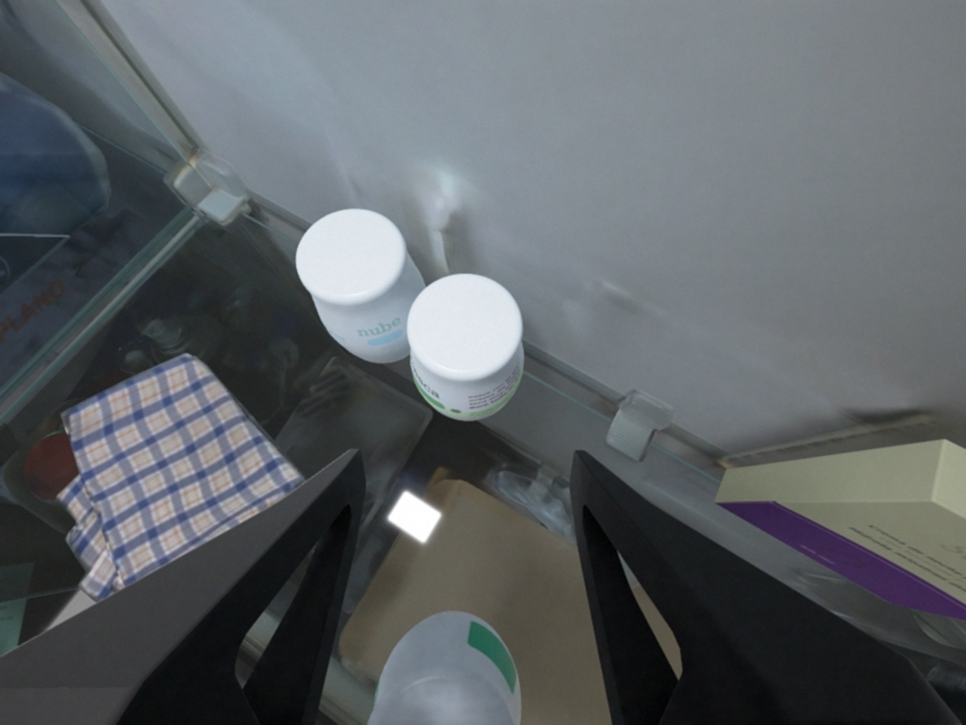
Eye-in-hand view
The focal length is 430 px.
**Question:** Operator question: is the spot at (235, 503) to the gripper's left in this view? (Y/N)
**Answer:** Y.

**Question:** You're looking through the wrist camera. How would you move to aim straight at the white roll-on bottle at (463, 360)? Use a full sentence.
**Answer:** The horizontal and vertical correction to target the white roll-on bottle at (463, 360) is 0.3 cm left and 0.7 cm up.

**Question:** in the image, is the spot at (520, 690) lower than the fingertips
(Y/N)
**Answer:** Y.

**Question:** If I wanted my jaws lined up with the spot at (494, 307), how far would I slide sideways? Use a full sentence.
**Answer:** For the fingers to line up with the spot at (494, 307), the hand should shift 1.0 cm right.

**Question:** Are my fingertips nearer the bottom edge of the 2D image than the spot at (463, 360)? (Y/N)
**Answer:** Y.

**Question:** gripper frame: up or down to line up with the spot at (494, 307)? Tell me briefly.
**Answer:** Go up.

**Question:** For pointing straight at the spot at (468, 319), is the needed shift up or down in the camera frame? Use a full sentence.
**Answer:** In image space, the end effector points at the spot at (468, 319) after moving up.

